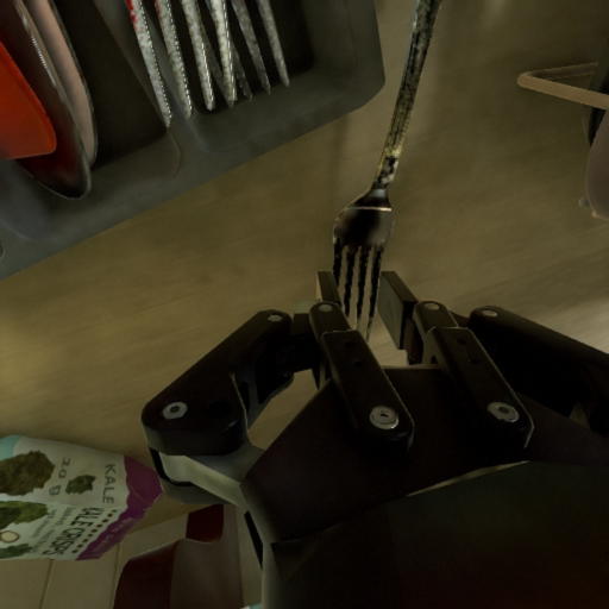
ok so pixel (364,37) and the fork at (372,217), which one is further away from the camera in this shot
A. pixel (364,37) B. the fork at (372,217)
B. the fork at (372,217)

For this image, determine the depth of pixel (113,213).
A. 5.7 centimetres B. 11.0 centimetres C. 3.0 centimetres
B. 11.0 centimetres

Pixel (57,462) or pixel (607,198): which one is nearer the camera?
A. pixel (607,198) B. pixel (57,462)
A. pixel (607,198)

